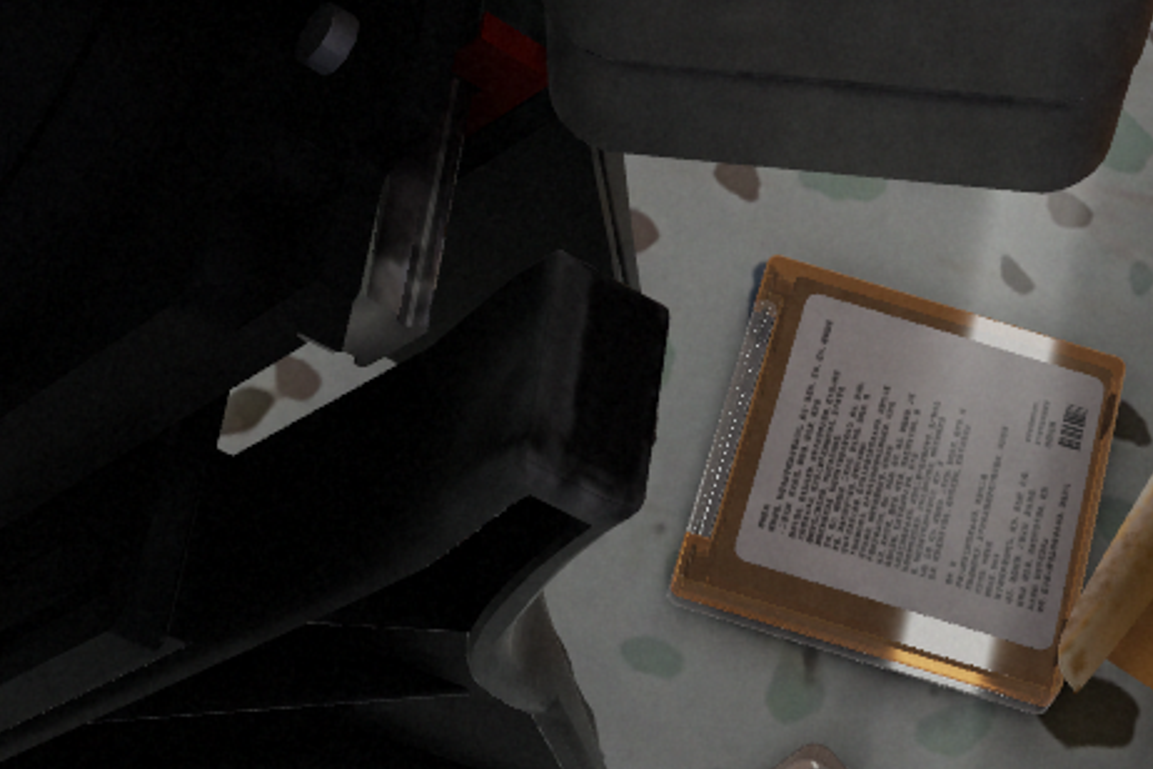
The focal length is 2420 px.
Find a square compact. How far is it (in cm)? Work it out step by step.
Position in the image: (919, 440)
Endpoints: (716, 427), (1090, 539)
Span in pixels = sqrt((1090 - 716)**2 + (539 - 427)**2) = 390 px
True span ~ 7.0 cm
Distance = focal length * true span / span in pixels = 2420 * 7.0 / 390 = 43.4 cm
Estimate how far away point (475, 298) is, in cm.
29.4
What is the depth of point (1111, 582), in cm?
29.5
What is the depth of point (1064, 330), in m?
0.47
